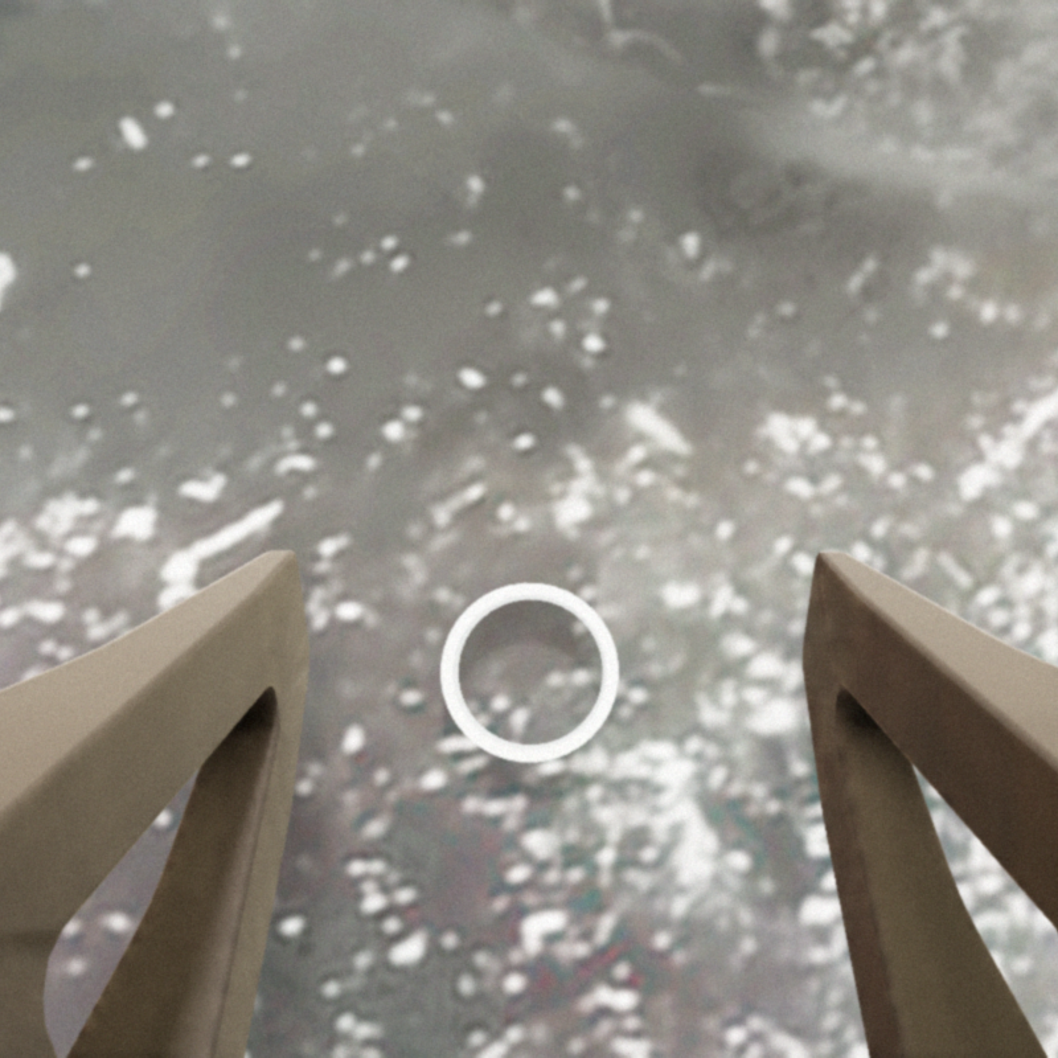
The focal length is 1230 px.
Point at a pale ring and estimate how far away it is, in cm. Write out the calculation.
Location: (593, 725)
Endpoints: (440, 672), (618, 672)
Size in pixels = 618 − 440 = 178 px
Real size ≈ 2.0 cm
Depth = focal length × real size / size in pixels = 1230 × 2.0 / 178 = 13.8 cm
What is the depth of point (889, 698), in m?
0.099
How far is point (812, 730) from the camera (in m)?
0.124
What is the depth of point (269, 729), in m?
0.115
